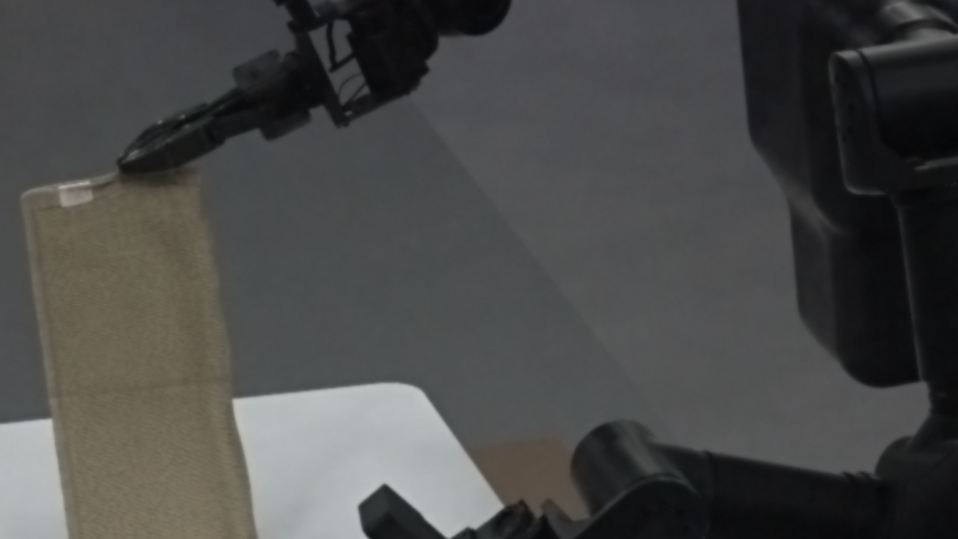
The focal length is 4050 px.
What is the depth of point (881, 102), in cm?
306.3
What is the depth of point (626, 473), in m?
3.005
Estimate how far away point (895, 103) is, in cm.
306.4
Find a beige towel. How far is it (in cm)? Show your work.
Pixel: (177, 498)
Edge pixels: (63, 501), (246, 460)
Size in the image = sqrt((246 - 63)**2 + (501 - 460)**2) = 188 px
True size ~ 16.8 cm
Distance from the camera = focal length * true size / size in the image = 4050 * 16.8 / 188 = 361.9 cm
